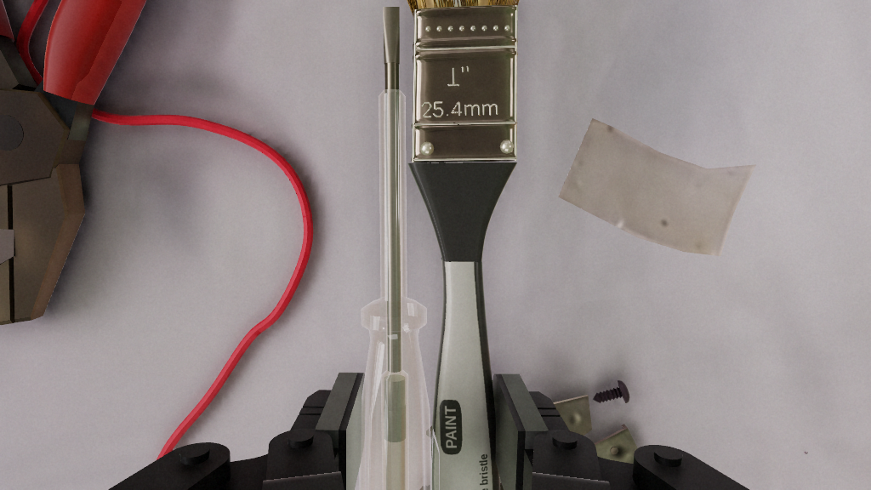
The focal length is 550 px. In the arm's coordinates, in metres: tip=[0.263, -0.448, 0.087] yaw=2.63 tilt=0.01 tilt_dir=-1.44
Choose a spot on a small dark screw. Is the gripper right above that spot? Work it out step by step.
Small dark screw: at (616, 394)
Where the gripper would land: (428, 373)
Offset right in the picture: about 0.060 m
Offset up in the picture: about -0.004 m
Picture right, in the arm's axes = (cos(yaw), sin(yaw)) = (cos(2.63), sin(2.63)) = (-0.872, 0.490)
Picture up, in the arm's axes = (-sin(yaw), cos(yaw)) = (-0.490, -0.872)
Move = offset right * picture right + offset up * picture up = 0.060 * (-0.872, 0.490) + (-0.004) * (-0.490, -0.872) = (-0.050, 0.033) m
Goal = tip + move = (0.263, -0.448) + (-0.050, 0.033) = (0.213, -0.415) m
Length of the move = sqrt((-0.050)^2 + 0.033^2) = 0.060 m
Lined up (within 0.02 m)? 0.060 >= 0.02, so no
